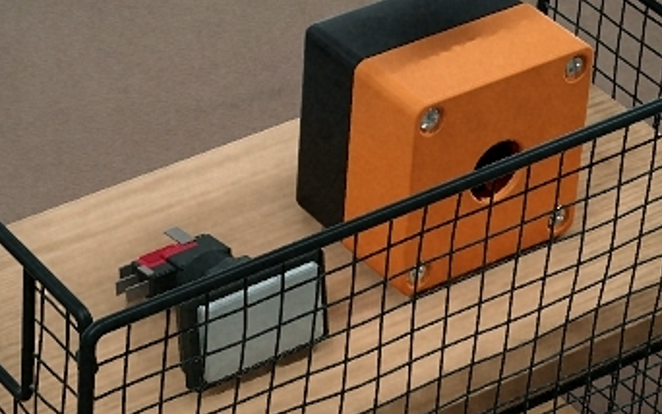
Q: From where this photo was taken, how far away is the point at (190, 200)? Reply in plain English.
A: That's 105.1cm.
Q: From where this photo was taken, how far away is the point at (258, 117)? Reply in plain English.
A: That's 137.5cm.
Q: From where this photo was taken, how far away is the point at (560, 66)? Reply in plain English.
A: That's 100.4cm.
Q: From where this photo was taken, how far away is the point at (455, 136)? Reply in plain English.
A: That's 98.9cm.
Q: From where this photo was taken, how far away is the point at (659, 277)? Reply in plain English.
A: That's 103.6cm.
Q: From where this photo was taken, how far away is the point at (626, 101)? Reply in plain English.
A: That's 140.7cm.
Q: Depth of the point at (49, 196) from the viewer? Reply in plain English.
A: 131.6cm from the camera.
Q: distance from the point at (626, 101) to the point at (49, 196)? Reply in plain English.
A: I get 27.0cm.
